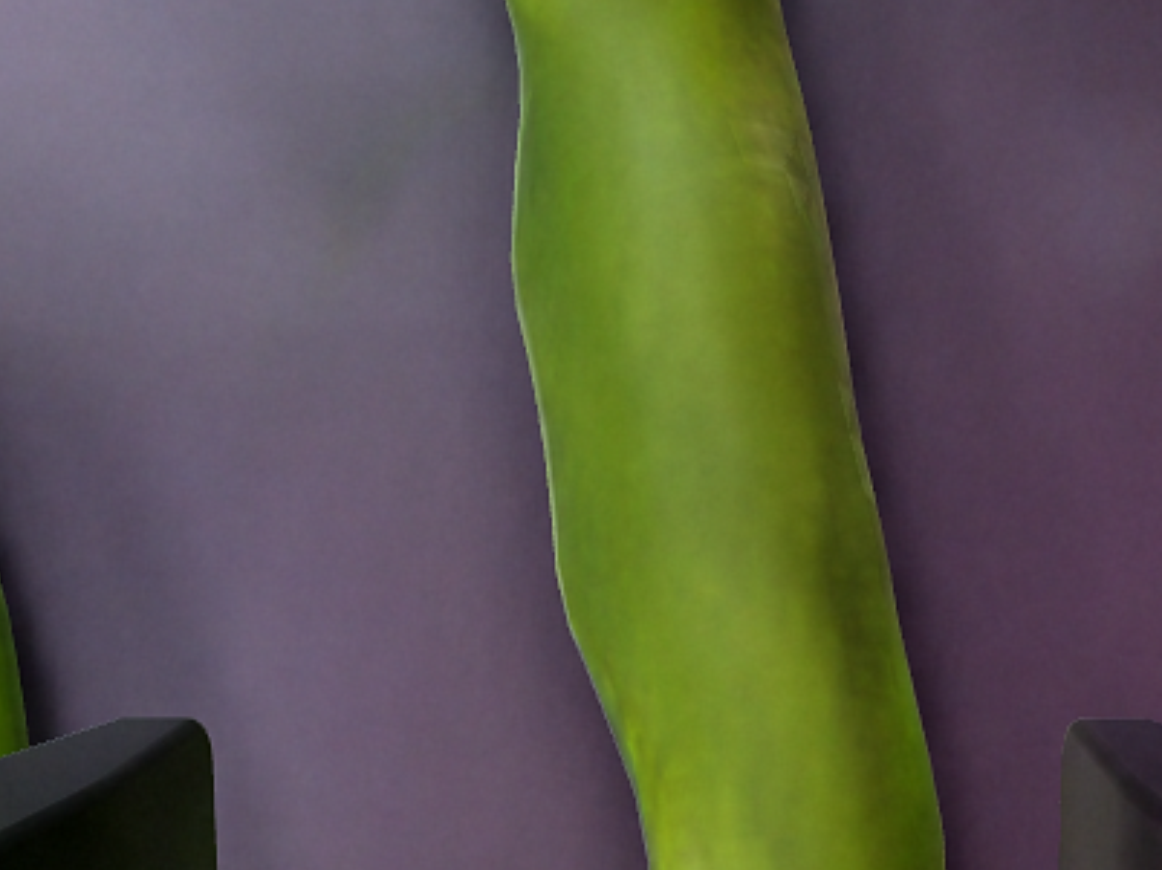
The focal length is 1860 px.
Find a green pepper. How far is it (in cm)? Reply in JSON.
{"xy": [651, 472], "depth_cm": 14.5}
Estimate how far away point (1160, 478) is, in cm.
16.9
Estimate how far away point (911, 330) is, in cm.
17.4
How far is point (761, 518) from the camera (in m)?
0.14
